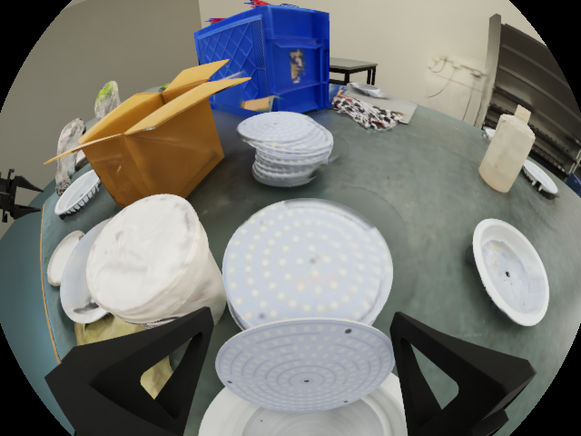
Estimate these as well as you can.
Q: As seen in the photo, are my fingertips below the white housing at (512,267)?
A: Yes
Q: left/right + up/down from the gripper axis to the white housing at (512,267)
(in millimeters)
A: Right: 302 mm and down: 36 mm
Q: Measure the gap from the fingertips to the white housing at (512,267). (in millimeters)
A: About 317 mm
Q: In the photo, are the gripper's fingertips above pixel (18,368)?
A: Yes
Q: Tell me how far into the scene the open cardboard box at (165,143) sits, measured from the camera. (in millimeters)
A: About 245 mm
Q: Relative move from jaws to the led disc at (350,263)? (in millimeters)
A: Right: 29 mm, up: 18 mm and forward: 34 mm
